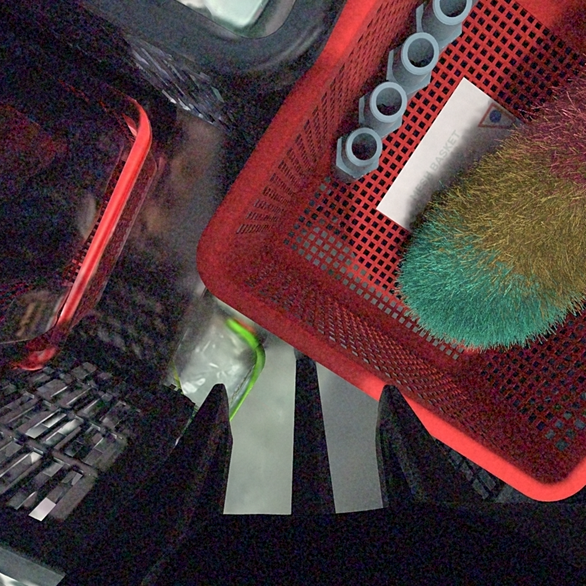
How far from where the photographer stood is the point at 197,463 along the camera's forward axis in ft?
0.280

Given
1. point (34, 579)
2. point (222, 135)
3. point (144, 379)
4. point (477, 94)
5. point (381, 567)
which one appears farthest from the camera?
point (144, 379)

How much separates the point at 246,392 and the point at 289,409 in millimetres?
251

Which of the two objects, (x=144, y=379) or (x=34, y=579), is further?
(x=144, y=379)

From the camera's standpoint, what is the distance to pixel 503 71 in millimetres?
287

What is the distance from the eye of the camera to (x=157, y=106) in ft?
1.264

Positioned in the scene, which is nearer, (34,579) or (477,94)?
(34,579)

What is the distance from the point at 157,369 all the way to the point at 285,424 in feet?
2.148

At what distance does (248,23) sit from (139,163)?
0.142m

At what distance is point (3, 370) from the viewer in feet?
1.053

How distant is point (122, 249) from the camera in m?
0.403

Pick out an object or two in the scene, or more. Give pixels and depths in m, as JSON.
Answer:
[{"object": "pipe adapter", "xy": [416, 49], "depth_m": 0.232}, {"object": "multicolor feather duster", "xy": [505, 261], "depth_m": 0.216}, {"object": "red plastic basket", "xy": [84, 300], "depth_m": 0.356}, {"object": "pipe fitting", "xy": [353, 167], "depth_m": 0.241}, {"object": "black crate", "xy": [270, 72], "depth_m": 0.146}, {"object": "slatted crate", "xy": [23, 559], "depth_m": 0.183}]

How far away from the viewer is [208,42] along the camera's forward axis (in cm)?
14.4

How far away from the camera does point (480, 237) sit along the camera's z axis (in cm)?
22.6

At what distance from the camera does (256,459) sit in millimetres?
1017

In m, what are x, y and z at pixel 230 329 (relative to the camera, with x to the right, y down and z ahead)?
(-0.135, 0.078, 0.734)

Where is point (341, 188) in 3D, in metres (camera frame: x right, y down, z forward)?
(0.043, -0.093, 0.302)

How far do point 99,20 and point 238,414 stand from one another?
0.943 m
